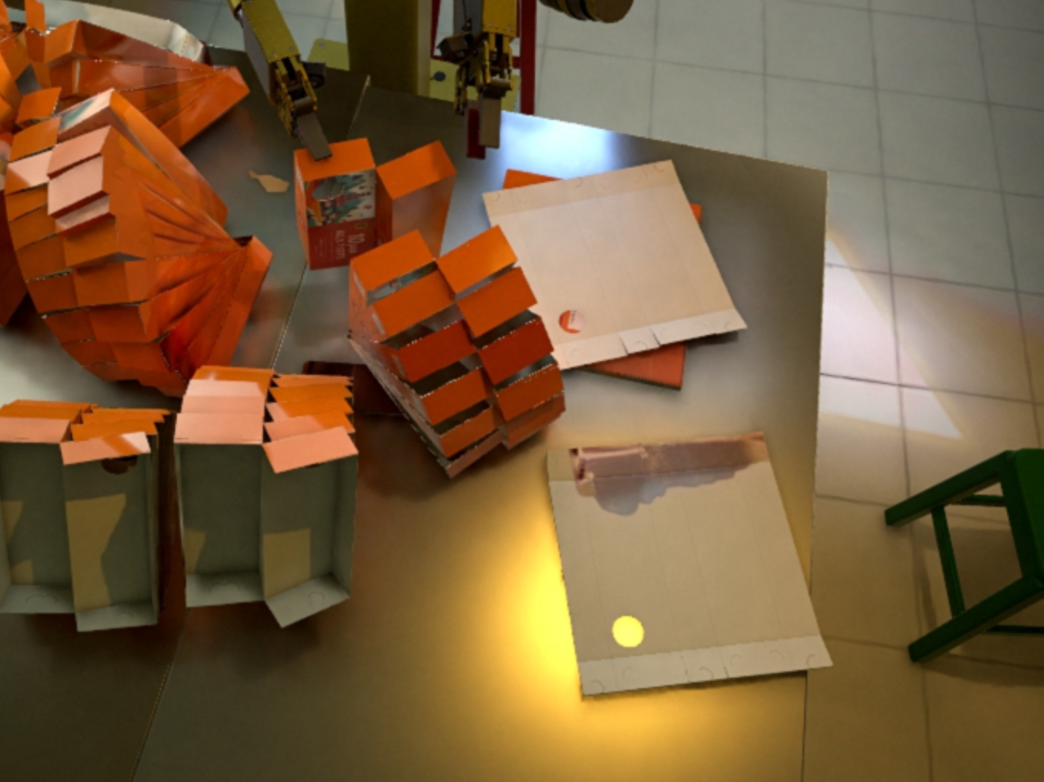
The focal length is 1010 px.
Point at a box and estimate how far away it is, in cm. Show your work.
Pixel: (335, 235)
Opposite edges: (297, 208), (452, 193)
Span in the image = sqrt((452 - 297)^2 + (208 - 193)^2) = 156 px
True span: about 20.1 cm
Depth = focal length * true span / span in the image = 1010 * 20.1 / 156 = 130.1 cm
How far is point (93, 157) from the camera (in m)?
1.25
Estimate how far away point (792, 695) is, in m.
1.29
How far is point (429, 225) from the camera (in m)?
1.33
